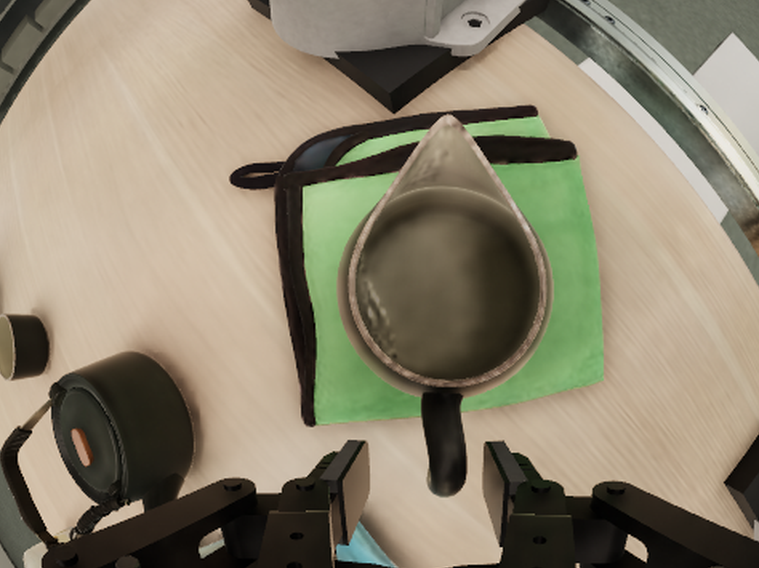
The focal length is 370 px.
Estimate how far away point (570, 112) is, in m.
0.191
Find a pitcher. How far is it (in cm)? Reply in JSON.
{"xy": [433, 256], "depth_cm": 17.2}
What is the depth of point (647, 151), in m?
0.190
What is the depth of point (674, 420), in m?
0.186
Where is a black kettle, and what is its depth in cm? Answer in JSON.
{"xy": [116, 380], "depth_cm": 14.1}
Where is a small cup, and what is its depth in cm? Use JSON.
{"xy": [32, 356], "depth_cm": 16.7}
